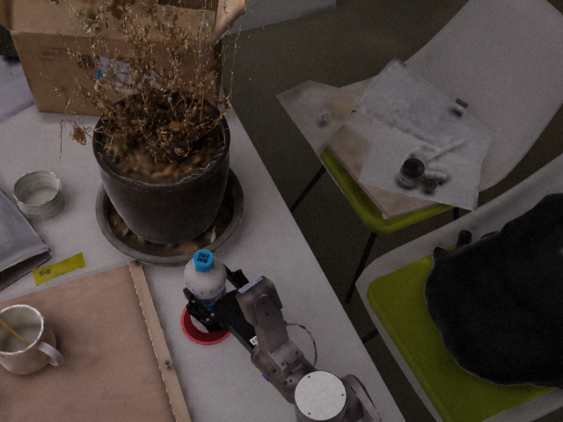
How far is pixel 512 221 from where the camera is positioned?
4.544 feet

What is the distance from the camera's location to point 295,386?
2.598 feet

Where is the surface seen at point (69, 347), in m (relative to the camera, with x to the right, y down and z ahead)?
(-0.345, 0.223, 1.005)

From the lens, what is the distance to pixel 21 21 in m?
1.12

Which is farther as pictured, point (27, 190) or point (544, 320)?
point (544, 320)

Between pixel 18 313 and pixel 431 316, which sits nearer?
pixel 18 313

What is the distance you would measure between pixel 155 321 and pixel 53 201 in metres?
0.30

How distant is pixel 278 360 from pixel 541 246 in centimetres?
76.5

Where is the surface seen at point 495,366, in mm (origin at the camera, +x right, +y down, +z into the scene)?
(435, 315, 1252)

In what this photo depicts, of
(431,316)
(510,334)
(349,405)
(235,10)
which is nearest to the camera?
(349,405)

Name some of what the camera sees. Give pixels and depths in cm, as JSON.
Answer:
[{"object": "small cup", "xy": [33, 187], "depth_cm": 117.5}, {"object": "small yellow label", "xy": [43, 275], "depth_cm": 107.6}, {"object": "plant pot", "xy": [189, 140], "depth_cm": 99.1}]

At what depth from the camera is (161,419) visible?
3.115 ft

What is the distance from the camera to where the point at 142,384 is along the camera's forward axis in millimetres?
979

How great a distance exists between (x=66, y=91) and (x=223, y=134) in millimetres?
396

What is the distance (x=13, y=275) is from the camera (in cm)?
107.4

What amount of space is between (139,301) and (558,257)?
2.791ft

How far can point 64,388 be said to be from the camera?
0.97m

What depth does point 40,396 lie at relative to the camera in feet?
3.14
